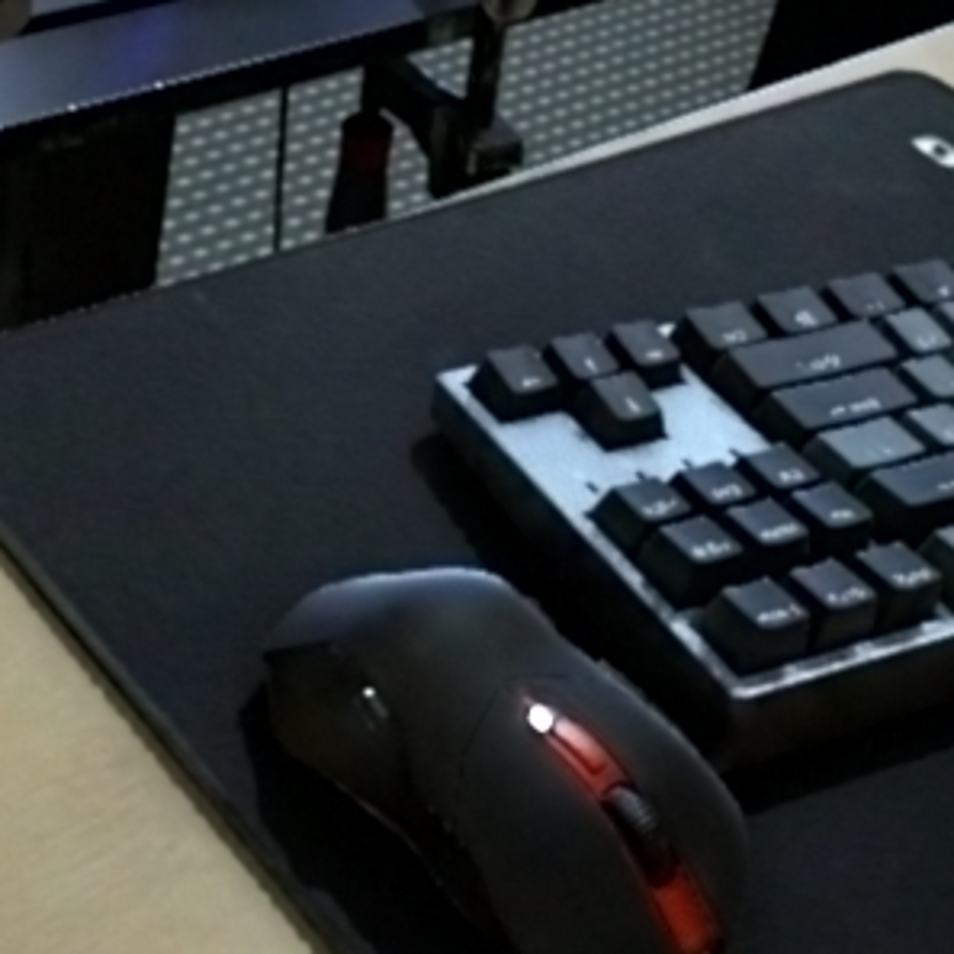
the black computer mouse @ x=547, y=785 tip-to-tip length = 12cm
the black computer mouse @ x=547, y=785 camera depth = 42cm
